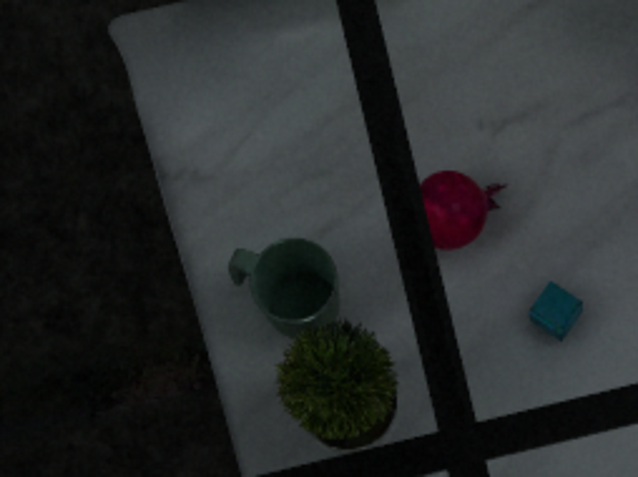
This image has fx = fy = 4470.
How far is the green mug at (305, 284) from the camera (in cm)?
457.3
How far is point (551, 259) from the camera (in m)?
4.634
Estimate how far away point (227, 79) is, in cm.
470.2
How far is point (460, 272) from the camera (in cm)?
463.3
